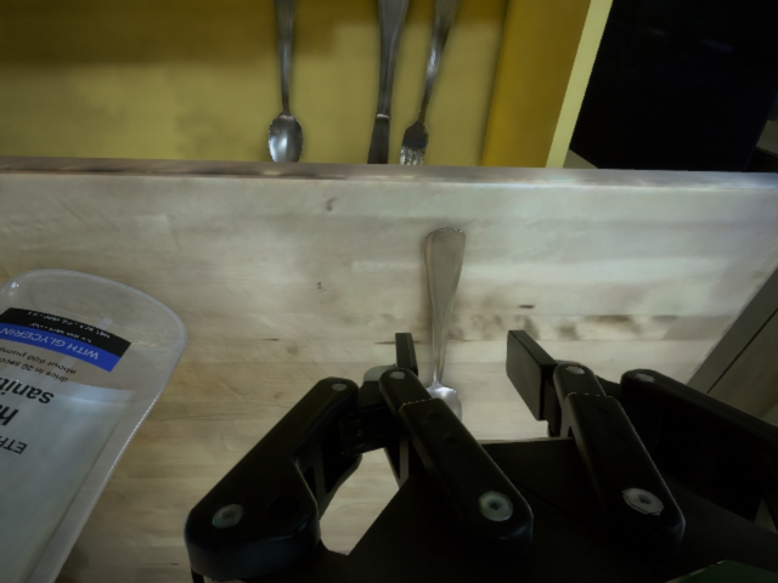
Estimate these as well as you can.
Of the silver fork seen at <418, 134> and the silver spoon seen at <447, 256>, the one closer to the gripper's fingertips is the silver spoon.
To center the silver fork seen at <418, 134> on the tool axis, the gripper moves 0.3 cm right and 12.3 cm up.
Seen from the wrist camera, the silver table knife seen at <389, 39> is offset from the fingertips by 2.8 cm left.
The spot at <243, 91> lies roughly 34.5 cm from the fingertips.
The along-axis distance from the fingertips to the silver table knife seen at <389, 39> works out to 23.3 cm.
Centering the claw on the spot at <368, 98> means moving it 4.8 cm left and 15.4 cm up.
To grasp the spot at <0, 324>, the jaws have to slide left.
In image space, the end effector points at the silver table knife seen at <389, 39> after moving up.
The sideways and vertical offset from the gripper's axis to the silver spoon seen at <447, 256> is 0.4 cm right and 3.0 cm up.
